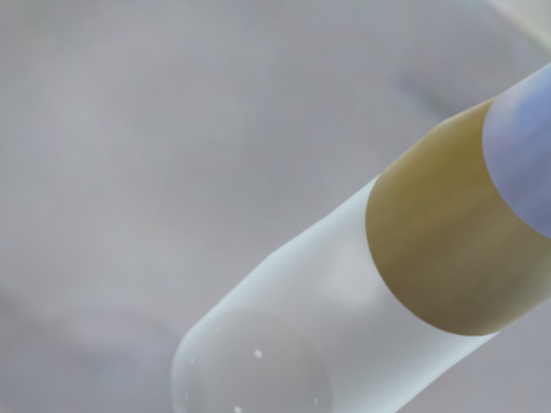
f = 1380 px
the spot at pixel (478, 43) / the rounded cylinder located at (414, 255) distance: 0.309 m
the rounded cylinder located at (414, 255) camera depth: 0.372 m
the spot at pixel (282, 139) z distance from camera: 0.590 m
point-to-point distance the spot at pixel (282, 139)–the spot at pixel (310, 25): 0.064 m
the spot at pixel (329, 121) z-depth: 0.604 m
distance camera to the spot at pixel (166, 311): 0.534 m
